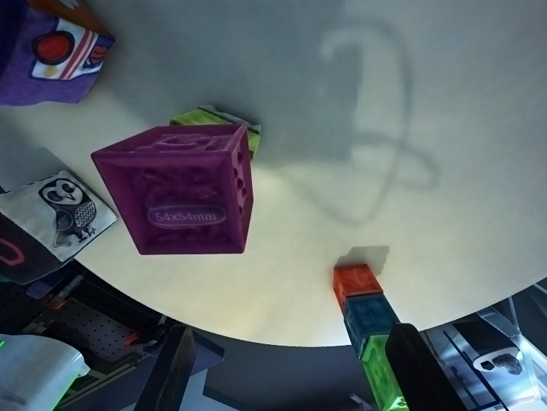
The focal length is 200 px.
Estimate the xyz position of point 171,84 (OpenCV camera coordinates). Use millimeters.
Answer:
(-104, -124, 204)

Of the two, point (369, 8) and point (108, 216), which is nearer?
point (369, 8)

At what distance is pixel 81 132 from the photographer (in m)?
0.22

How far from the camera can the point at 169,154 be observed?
76 mm

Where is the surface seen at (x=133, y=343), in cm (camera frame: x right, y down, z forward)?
(-30.0, 29.5, 42.9)

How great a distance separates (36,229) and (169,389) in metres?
0.23

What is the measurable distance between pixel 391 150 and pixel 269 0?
199mm

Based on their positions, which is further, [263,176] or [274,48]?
[263,176]

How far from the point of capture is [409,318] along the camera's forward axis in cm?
40.9

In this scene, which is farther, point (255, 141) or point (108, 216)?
point (108, 216)

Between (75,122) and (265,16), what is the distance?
22.6 centimetres

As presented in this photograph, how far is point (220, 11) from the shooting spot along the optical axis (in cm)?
17.9

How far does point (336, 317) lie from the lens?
1.310 ft

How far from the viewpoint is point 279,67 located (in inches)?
7.87

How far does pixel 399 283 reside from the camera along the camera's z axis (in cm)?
35.8

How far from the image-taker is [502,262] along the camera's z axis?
1.123 ft

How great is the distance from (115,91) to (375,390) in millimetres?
432
